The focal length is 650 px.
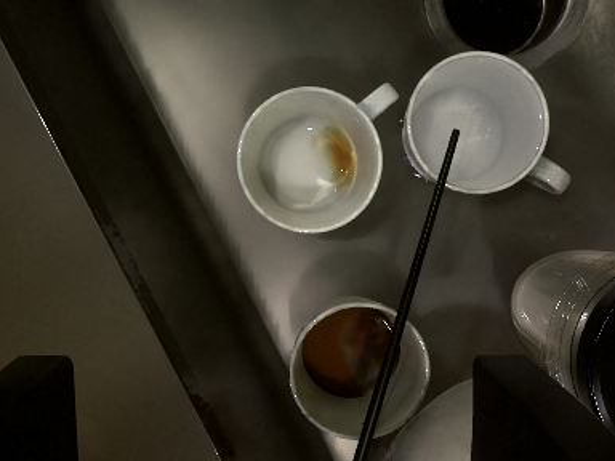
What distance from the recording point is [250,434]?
1.249ft

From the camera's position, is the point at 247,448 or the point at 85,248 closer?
the point at 85,248

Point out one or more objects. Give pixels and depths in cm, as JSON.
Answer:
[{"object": "black utensil", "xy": [399, 317], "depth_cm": 40.1}, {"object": "white mug", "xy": [518, 130], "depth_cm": 40.6}, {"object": "white cup", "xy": [305, 160], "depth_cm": 46.5}]

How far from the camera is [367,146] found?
425mm

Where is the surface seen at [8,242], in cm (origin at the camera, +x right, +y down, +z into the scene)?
(-13.4, 0.5, 29.2)

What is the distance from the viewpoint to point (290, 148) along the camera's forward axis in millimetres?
464

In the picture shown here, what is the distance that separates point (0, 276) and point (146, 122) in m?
0.194

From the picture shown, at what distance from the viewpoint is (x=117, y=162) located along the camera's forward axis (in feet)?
1.249

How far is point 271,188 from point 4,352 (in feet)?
0.716

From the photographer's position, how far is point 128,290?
0.961 ft

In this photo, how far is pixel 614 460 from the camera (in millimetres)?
60

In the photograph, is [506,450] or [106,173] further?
[106,173]

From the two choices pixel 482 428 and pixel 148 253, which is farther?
pixel 148 253

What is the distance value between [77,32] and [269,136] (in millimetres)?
142

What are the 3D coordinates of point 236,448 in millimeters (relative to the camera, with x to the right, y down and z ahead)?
(-38, 118, 350)

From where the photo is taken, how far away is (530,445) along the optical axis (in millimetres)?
70

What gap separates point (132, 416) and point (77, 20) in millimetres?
272

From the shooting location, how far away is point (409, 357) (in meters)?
0.446
